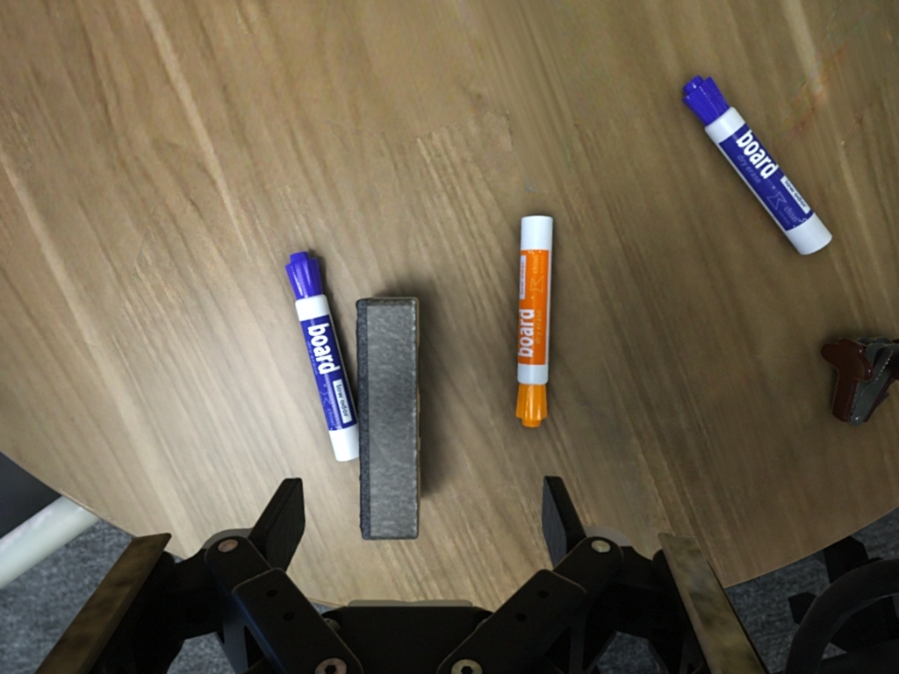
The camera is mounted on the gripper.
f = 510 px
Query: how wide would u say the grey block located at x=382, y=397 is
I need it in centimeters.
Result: 3.1 cm.
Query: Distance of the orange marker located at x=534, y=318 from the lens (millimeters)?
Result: 288 mm.
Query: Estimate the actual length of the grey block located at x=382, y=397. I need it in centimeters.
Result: 12.4 cm.
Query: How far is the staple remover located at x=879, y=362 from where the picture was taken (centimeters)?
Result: 30.1 cm.
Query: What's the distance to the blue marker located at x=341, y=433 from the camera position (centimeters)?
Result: 29.0 cm.
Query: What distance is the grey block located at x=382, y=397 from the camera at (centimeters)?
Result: 25.5 cm.
